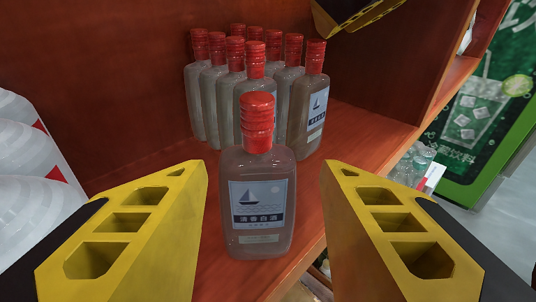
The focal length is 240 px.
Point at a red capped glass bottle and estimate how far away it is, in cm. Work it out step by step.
Position in the image: (308, 107)
Endpoints: (301, 160), (311, 74)
Size in the image = √((311 − 301)² + (160 − 74)²) = 87 px
Physical size ≈ 11.8 cm
Depth = focal length × physical size / size in the image = 240 × 11.8 / 87 = 32.6 cm
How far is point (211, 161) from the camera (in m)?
0.352
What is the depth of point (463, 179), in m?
1.551
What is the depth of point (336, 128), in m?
0.433
